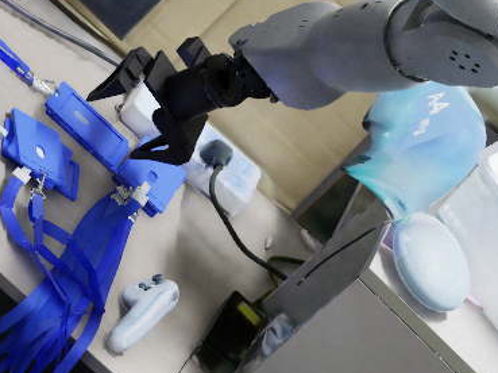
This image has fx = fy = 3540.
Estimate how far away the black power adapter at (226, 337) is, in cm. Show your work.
True span ~ 5.3 cm
Endpoints: (207, 326), (247, 349)
Apparent span = sqrt((247 - 207)**2 + (349 - 326)**2) = 46 px
Distance from the camera = focal length * true span / apparent span = 3540 * 5.3 / 46 = 407.9 cm
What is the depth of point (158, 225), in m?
4.218
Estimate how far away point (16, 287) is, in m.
3.948
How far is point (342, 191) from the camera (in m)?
4.396
